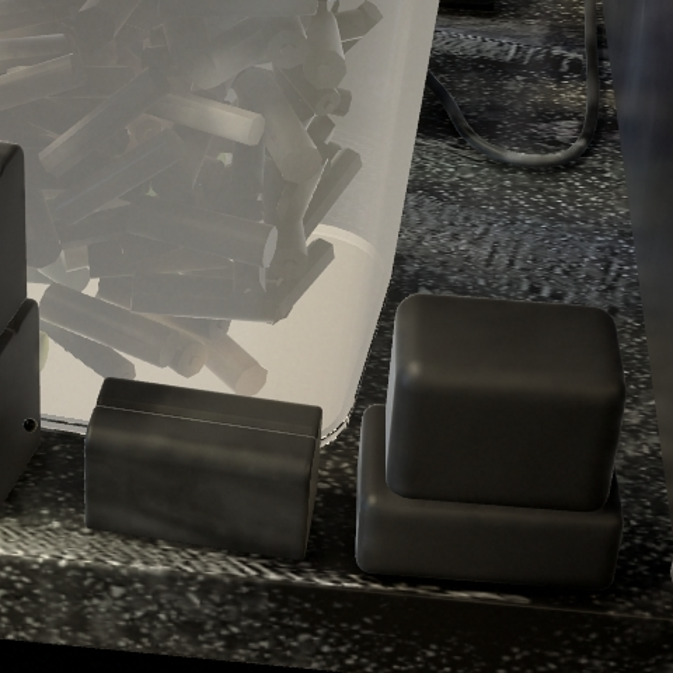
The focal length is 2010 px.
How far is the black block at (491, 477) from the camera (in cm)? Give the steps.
Real size ~ 8.7 cm
Edge pixels: (484, 581), (505, 298)
Apparent size = sqrt((505 - 484)**2 + (581 - 298)**2) = 284 px
Depth = focal length * real size / apparent size = 2010 * 8.7 / 284 = 61.6 cm
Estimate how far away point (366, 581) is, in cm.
62.5
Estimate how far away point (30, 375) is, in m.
0.649
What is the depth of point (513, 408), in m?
0.588
